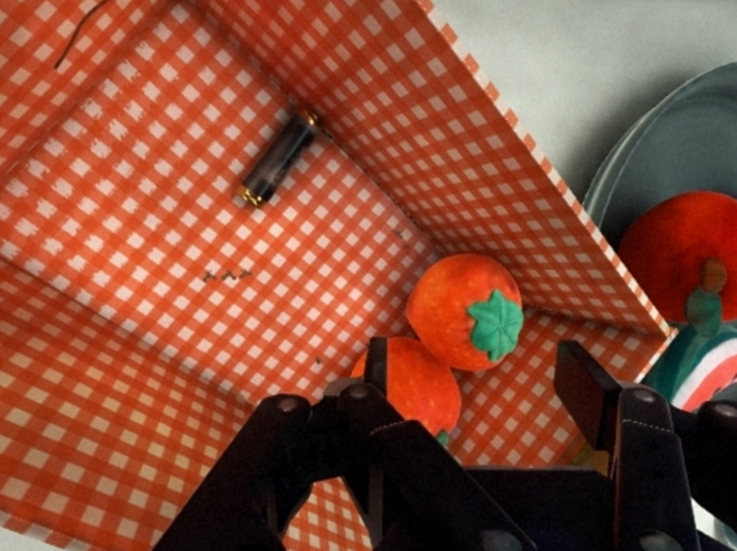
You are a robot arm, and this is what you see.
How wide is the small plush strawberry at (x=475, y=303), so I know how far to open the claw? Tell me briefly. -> roughly 2.2 in
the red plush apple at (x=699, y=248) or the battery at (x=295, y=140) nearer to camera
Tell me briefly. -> the battery
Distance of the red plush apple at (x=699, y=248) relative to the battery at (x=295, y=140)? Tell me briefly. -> ~8.6 in
